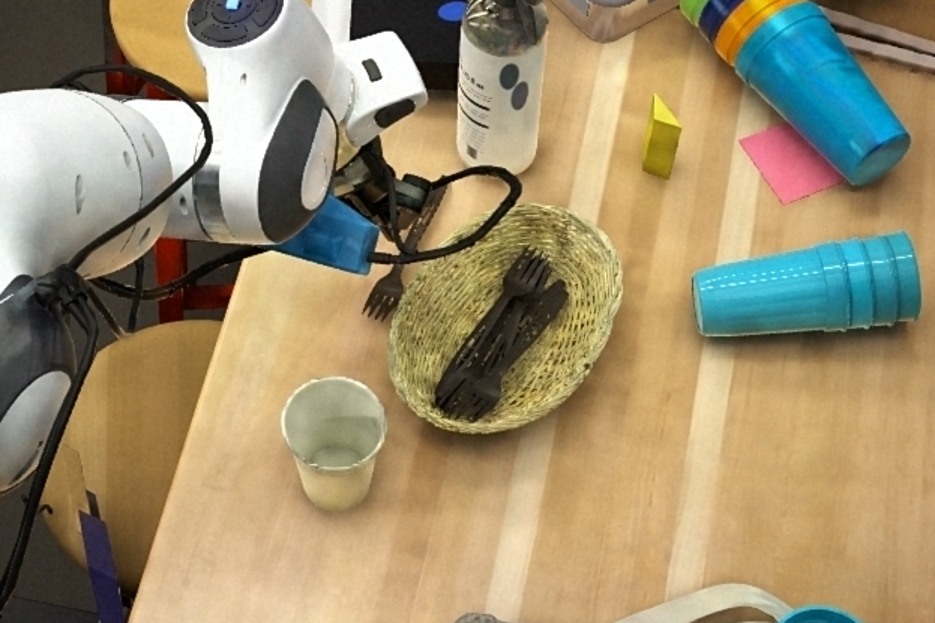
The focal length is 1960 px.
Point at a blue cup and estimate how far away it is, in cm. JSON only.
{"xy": [821, 83], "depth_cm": 168.1}
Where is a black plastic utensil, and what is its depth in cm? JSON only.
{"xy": [389, 282], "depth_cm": 165.2}
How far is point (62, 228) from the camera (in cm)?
102.2
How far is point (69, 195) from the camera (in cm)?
102.1
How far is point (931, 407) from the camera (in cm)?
158.3
